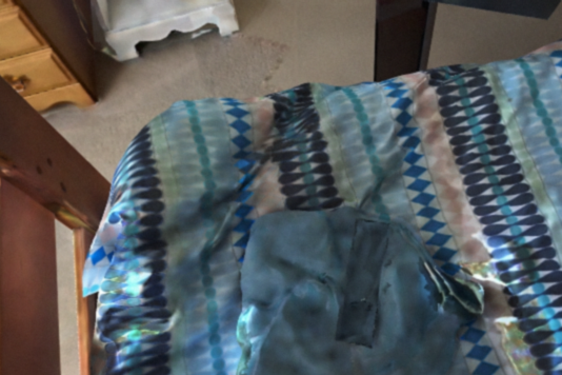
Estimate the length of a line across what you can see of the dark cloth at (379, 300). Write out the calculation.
Actual size ≈ 34.1 cm
Edges: (242, 304), (482, 298)
Size in the image = sqrt((482 - 242)^2 + (304 - 298)^2) = 240 px
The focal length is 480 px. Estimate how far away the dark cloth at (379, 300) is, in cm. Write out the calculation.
Depth = focal length * actual size / size in the image = 480 * 34.1 / 240 = 68.2 cm
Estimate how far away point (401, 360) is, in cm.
66.1
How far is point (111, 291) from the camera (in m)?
0.64
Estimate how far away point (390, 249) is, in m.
0.72
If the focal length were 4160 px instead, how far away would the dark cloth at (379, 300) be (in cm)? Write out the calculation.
Depth = focal length * actual size / size in the image = 4160 * 34.1 / 240 = 591.1 cm
